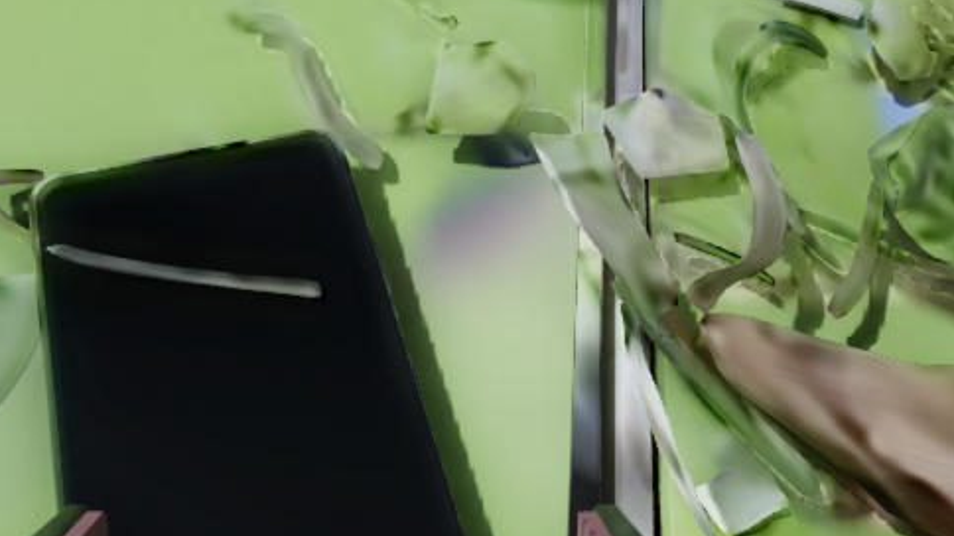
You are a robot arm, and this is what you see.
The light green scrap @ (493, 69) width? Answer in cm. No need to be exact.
3 cm.
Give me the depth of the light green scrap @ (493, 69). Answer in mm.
191 mm.
